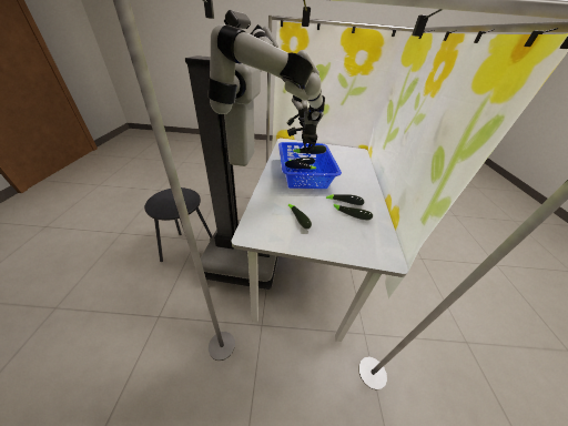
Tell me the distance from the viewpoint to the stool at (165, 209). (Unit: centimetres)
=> 131.4 centimetres
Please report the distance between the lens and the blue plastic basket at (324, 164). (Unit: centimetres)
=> 120.9 centimetres
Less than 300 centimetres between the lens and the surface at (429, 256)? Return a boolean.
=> true
